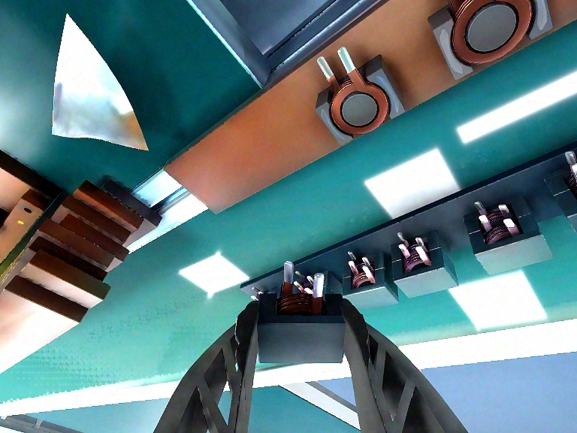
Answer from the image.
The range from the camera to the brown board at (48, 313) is 212 mm.
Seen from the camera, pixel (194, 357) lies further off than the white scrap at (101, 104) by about 313 mm.
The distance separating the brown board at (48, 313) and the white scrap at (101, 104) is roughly 138 mm.
